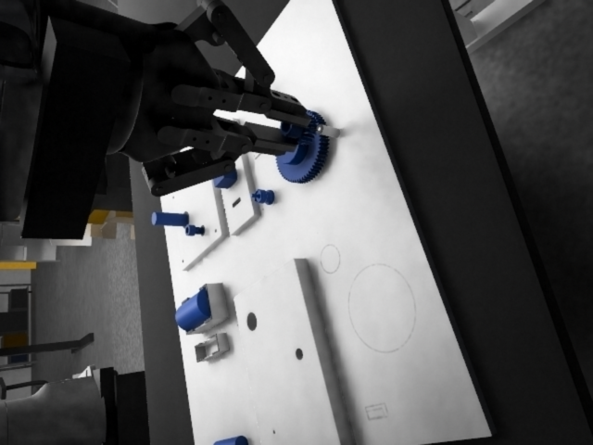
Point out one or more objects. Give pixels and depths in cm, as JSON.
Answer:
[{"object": "large blue cylinder", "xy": [192, 315], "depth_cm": 47.6}]

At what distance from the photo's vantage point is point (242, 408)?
17.60 inches

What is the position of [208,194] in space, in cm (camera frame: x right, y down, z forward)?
(-10.1, -3.2, 51.1)

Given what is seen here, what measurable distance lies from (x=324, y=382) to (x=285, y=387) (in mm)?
50

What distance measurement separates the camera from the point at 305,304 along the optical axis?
0.358 metres

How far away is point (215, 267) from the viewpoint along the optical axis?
50.5 centimetres

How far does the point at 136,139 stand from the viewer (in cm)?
26.4

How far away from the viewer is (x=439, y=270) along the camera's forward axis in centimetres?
28.6

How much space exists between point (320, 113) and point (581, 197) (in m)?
0.788

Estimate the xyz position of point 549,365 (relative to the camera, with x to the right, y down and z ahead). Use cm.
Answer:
(13.2, 7.5, 23.2)

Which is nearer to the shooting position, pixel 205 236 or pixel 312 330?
pixel 312 330

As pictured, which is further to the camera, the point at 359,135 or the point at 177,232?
the point at 177,232

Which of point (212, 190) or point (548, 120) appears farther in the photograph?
point (548, 120)

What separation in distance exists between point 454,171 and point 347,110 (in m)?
0.106

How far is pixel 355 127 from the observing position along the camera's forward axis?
1.124 feet

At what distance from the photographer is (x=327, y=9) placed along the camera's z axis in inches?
14.77

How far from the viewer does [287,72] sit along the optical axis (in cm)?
41.5

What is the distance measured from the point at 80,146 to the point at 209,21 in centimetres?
10.9
